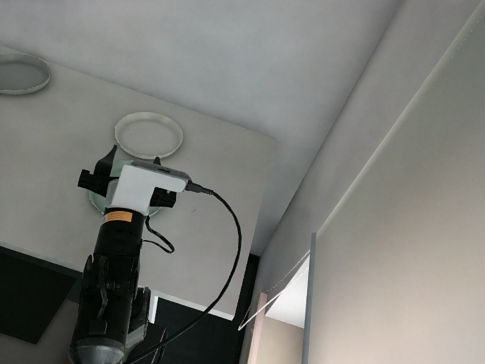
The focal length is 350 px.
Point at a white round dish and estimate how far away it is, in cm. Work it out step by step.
Pixel: (134, 139)
Edges: (114, 135), (182, 135)
Apparent span = 182 − 114 = 68 px
Physical span ≈ 18.5 cm
Depth = focal length × physical span / apparent span = 350 × 18.5 / 68 = 95.2 cm
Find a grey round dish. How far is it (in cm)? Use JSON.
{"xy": [33, 74], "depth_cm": 103.5}
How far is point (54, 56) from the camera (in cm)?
108.6
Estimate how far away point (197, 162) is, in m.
0.968
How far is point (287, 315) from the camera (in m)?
1.086
